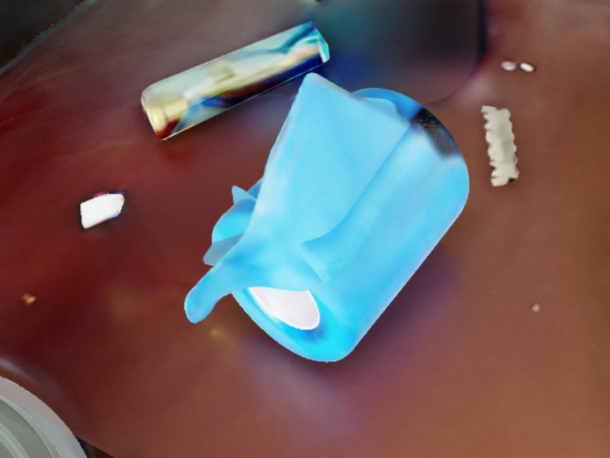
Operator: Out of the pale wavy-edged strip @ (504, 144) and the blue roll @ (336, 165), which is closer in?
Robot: The blue roll
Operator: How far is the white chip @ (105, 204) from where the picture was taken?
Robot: 0.260 m
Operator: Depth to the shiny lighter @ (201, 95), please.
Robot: 0.283 m
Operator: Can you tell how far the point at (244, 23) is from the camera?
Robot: 0.336 m
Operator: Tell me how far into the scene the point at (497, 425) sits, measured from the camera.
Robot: 0.191 m
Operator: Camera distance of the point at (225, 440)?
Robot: 0.197 m
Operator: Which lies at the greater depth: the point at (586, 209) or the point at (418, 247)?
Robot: The point at (586, 209)
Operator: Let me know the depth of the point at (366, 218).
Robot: 0.184 m
